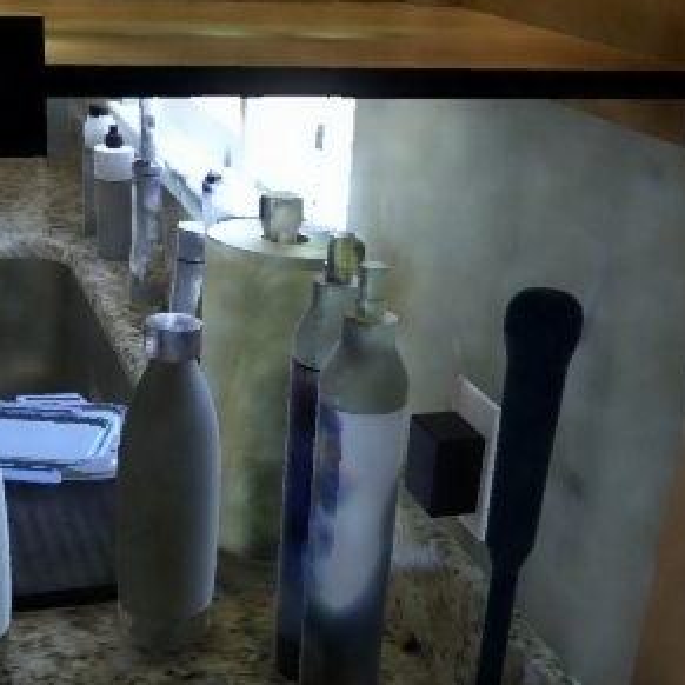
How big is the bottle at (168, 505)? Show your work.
Physical size: about 28.1 cm
Opposite edges: (168, 313), (168, 649)
Size in the image = 649 - 313 = 336 px
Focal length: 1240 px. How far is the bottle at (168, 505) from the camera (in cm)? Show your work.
Depth = focal length * physical size / size in the image = 1240 * 28.1 / 336 = 103.7 cm
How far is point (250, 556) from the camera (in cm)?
113.6
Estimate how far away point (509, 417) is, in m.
0.765
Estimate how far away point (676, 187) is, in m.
0.688
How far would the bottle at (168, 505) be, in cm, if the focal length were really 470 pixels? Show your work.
Depth = focal length * physical size / size in the image = 470 * 28.1 / 336 = 39.3 cm
